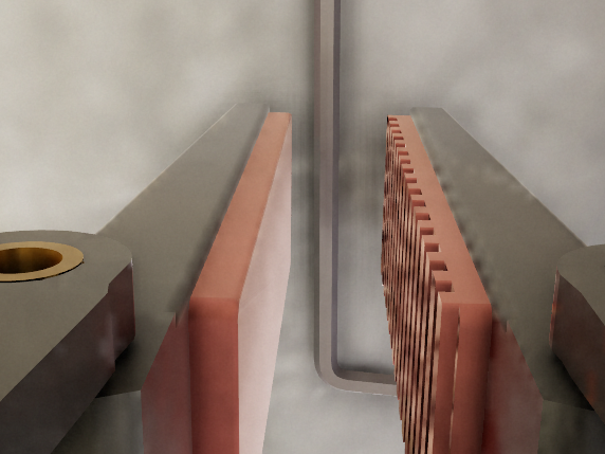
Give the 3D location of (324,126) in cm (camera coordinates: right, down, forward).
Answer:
(0.3, -1.4, 13.2)

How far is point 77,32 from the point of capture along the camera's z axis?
5.23 inches

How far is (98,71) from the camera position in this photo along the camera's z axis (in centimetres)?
13.4

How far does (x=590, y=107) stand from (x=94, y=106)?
0.071 m

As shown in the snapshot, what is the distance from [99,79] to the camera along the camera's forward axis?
5.30 inches

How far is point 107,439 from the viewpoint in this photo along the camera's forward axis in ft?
0.139

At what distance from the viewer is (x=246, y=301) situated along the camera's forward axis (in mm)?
62

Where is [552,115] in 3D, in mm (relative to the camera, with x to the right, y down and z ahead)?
(36, -16, 134)

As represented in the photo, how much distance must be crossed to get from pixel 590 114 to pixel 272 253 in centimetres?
6.6

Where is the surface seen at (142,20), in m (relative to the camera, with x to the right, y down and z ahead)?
(-0.022, -0.029, 0.132)

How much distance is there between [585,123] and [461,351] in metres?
0.086

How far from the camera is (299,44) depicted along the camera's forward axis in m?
0.132

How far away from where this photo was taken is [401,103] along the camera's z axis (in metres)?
0.134

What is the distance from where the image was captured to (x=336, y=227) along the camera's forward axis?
137mm

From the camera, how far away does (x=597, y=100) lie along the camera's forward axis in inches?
5.23
